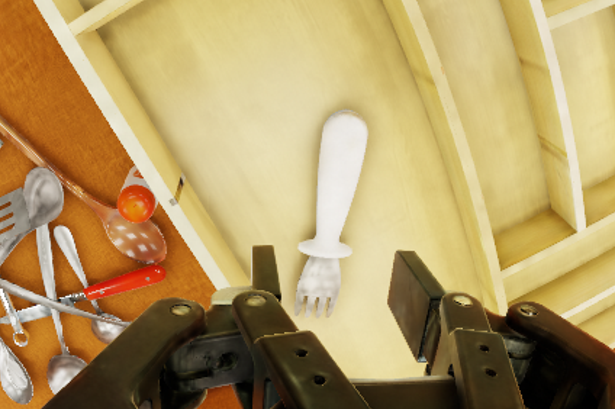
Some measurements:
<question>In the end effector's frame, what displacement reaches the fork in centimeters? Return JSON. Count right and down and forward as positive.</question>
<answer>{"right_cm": 2.2, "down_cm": -0.4, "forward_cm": 10.1}</answer>
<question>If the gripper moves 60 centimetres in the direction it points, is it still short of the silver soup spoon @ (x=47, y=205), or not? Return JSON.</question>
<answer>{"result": false}</answer>
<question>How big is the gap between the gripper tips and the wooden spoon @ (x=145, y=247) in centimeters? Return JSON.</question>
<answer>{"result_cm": 28.4}</answer>
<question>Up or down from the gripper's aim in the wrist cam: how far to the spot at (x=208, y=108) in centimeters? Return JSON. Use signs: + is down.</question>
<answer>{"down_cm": -4.5}</answer>
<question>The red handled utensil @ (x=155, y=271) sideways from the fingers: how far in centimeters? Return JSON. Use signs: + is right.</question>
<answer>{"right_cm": -10.8}</answer>
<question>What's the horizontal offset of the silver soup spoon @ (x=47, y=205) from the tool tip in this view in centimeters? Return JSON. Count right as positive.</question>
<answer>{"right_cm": -20.4}</answer>
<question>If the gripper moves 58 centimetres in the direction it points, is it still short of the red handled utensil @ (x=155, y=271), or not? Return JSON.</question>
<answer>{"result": false}</answer>
